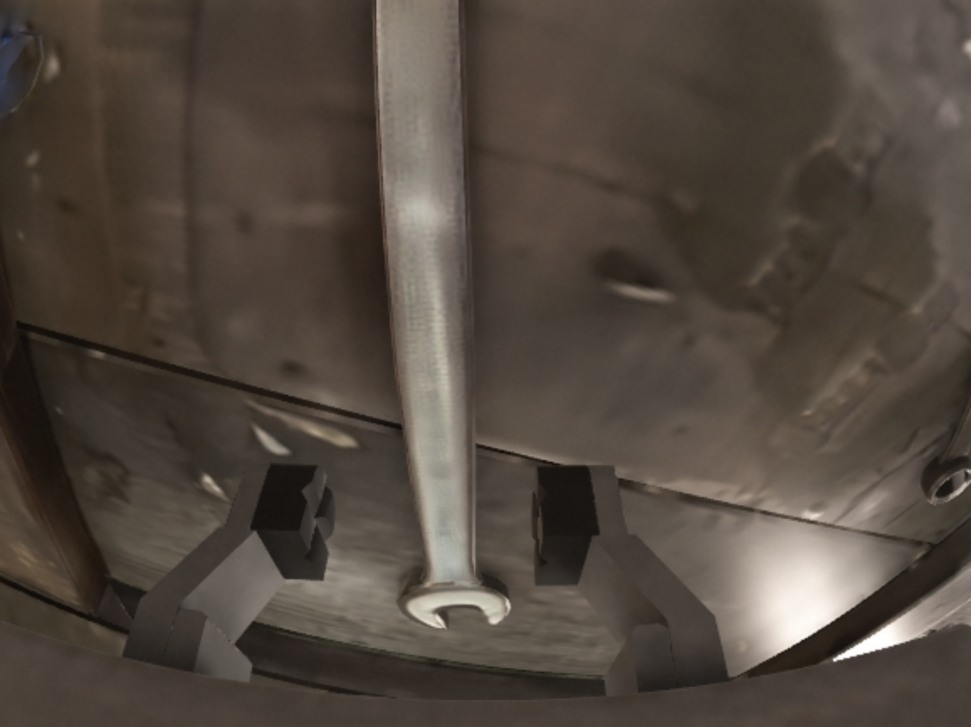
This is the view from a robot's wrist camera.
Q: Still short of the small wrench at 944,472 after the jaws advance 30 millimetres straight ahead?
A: no
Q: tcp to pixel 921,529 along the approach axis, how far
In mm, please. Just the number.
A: 24
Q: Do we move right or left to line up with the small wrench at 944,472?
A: right
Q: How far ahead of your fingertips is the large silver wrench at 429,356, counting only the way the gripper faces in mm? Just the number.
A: 19
